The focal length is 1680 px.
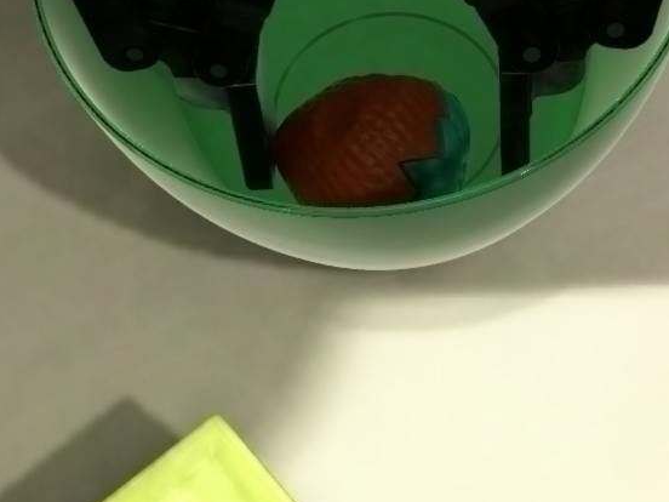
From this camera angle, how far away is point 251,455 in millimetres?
353

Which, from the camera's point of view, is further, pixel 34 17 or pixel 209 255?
pixel 34 17

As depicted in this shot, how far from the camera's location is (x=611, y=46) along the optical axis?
0.373 meters

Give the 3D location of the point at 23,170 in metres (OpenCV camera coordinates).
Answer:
(-0.085, -0.022, 0.458)

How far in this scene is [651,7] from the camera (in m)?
0.365

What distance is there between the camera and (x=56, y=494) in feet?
1.354

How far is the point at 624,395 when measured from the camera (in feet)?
1.345

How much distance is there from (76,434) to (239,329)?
4.9 cm

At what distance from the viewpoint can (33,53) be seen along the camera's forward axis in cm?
47.6

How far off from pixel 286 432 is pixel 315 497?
0.019 metres

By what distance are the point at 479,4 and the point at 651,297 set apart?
0.100m

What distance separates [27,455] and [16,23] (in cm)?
13.3

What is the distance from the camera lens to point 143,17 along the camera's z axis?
0.376 metres

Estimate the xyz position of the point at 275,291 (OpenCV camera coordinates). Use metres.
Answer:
(-0.015, 0.010, 0.433)

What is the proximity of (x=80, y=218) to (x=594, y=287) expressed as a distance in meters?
0.136

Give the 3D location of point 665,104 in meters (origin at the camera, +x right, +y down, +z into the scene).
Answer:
(0.087, -0.038, 0.448)

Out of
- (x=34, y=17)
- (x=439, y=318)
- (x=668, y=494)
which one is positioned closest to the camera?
(x=668, y=494)

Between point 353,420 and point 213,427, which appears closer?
point 213,427

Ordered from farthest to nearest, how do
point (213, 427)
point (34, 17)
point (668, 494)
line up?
point (34, 17) → point (668, 494) → point (213, 427)

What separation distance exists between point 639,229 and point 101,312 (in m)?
0.140

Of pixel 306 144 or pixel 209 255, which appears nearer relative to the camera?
pixel 306 144

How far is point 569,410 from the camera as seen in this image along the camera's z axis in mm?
410

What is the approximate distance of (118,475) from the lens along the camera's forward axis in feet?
1.356
